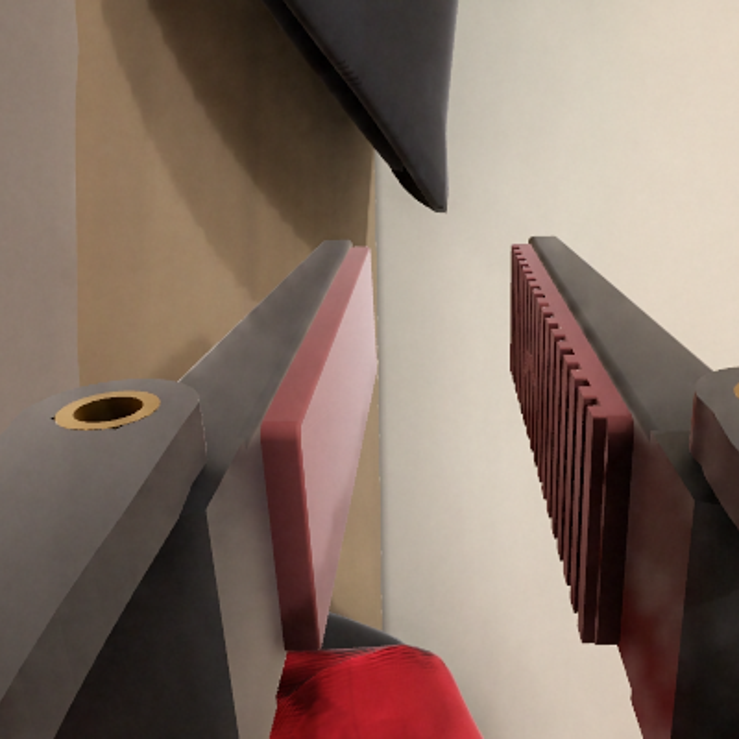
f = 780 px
Question: State whether point [198, 270] appears left or right of the gripper.
Answer: Left!

Question: According to the camera on the gripper, do we move up or down to point at point [440, 104]?
Answer: Go up to aim at point [440, 104].

Question: sideways and vertical correction to aim the gripper at point [424, 87]?
Answer: The move is 3mm to the left and 34mm up.

Question: Determine if the end effector, advanced 30mm along its pointing direction, would still be short of point [424, 87]. True or false?
Answer: true

Question: Tell me whether the jaws would still fall short of point [198, 270] once pushed 73mm along their axis. True or false?
Answer: false

Question: Looking down the gripper's axis, how far ahead of the tips is point [440, 104]?
Answer: 81mm more.

